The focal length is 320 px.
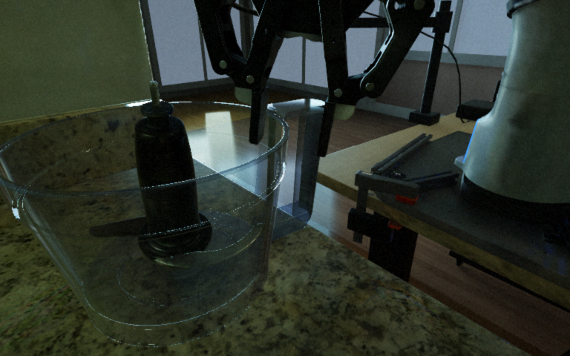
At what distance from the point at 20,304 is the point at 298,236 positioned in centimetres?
26.0

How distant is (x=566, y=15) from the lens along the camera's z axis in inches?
14.27

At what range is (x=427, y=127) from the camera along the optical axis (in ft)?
3.015

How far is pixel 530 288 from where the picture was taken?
0.396 metres

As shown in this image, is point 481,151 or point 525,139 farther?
point 481,151

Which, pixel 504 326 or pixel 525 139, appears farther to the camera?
pixel 504 326

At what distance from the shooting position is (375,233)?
1.836 ft

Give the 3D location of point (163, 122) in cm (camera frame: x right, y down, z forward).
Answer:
(-8.4, -3.8, 22.4)

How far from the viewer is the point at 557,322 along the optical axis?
1331 millimetres

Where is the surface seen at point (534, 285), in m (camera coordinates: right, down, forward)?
(0.304, 0.131, 0.392)

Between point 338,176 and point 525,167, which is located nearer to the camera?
point 525,167

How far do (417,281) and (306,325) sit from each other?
148.0cm

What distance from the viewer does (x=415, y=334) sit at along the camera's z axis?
0.810 feet

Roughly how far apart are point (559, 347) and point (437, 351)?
4.803ft

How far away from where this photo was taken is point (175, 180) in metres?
0.239

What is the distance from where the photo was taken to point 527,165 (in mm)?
430

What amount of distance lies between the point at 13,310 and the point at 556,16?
62.2 centimetres
